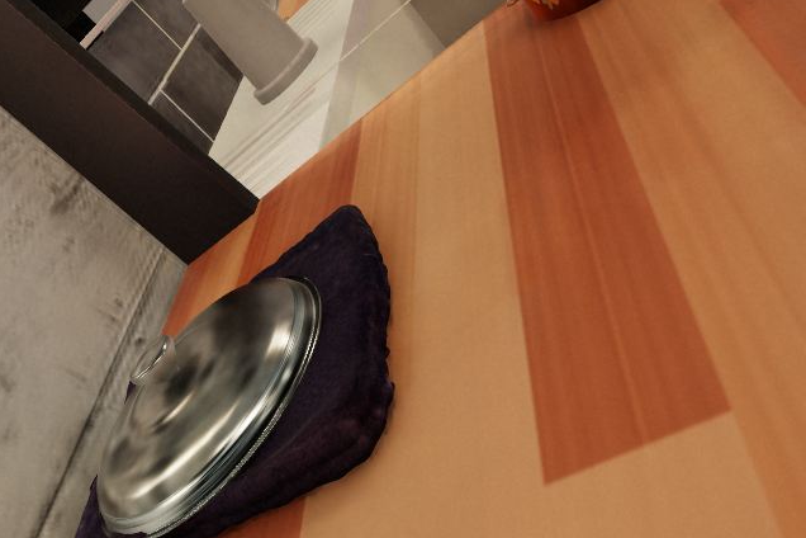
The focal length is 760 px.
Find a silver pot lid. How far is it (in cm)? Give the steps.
Pixel: (205, 406)
Edge pixels: (102, 530), (293, 275)
Apparent size = √((293 - 102)² + (530 - 275)²) = 319 px
Physical size ≈ 8.7 cm
Distance from the camera = focal length × physical size / apparent size = 760 × 8.7 / 319 = 20.7 cm
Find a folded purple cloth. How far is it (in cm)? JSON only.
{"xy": [356, 316], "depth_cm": 18.6}
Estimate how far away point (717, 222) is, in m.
0.13
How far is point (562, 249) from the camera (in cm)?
16.0
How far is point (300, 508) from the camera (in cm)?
17.0
